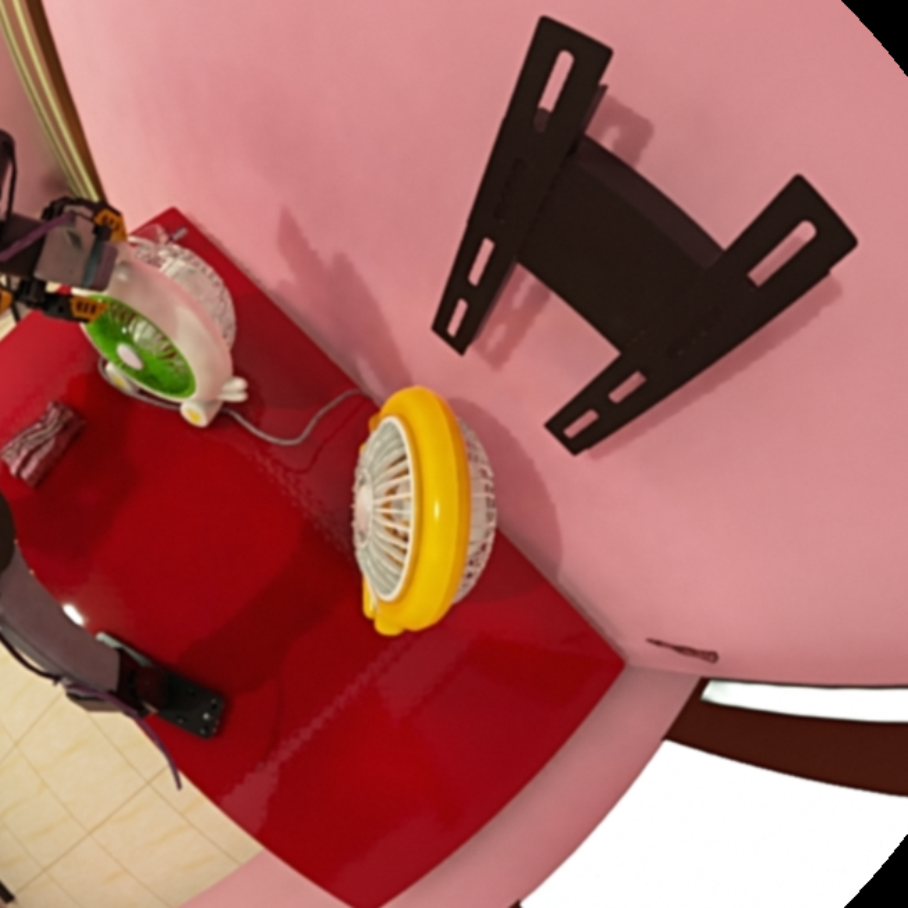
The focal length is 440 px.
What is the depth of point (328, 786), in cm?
46.2
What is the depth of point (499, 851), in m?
0.429
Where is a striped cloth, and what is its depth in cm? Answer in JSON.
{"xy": [29, 464], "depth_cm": 52.7}
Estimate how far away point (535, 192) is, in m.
0.190
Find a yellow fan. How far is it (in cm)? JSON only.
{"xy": [417, 476], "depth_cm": 35.5}
